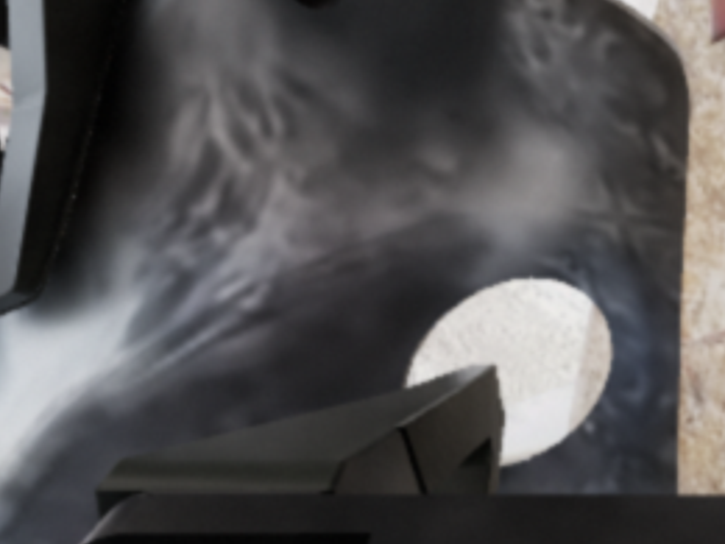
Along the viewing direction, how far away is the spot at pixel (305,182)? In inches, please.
6.9

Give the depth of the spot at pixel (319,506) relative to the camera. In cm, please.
8.5

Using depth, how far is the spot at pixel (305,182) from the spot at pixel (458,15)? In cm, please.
4.1

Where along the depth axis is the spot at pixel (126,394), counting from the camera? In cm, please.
17.8

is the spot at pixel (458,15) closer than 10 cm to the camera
no

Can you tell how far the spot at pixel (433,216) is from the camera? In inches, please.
6.7

